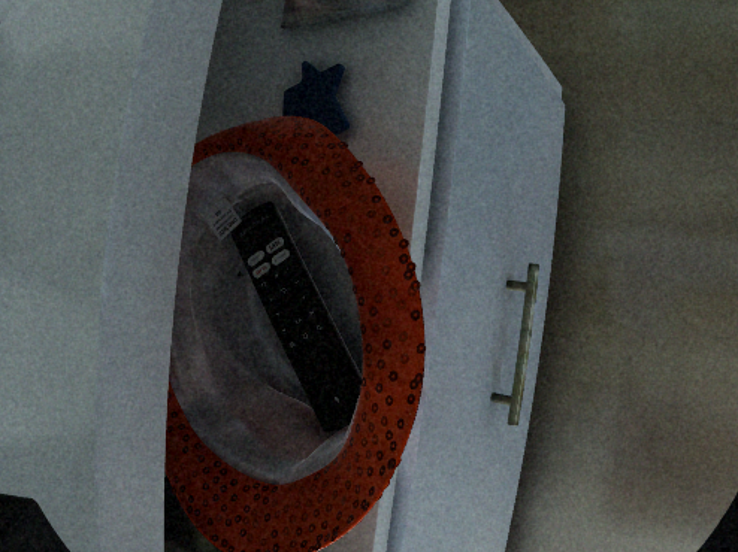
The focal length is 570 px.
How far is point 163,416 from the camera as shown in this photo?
19.9 centimetres

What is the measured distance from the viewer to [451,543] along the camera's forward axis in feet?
1.436

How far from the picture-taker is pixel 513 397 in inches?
17.96

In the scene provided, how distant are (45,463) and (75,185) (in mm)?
110

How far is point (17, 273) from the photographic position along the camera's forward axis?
217 millimetres

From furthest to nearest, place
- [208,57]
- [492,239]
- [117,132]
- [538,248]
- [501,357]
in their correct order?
1. [538,248]
2. [501,357]
3. [492,239]
4. [208,57]
5. [117,132]

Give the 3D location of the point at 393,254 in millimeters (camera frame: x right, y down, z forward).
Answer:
(11, -9, 248)

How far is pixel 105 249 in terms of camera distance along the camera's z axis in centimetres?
17.5

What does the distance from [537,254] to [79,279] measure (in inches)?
17.33

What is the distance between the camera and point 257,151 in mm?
306

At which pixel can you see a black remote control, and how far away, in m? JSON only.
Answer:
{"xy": [274, 269], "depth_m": 0.368}

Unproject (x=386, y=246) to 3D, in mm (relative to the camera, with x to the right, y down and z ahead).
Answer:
(7, -13, 250)

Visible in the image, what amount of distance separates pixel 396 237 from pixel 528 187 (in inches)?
11.21

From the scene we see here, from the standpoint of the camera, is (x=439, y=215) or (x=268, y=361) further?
(x=268, y=361)

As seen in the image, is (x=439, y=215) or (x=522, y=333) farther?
(x=522, y=333)

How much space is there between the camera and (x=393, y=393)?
233mm

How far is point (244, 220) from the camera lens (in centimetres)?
38.0

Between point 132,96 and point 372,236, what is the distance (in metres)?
0.121
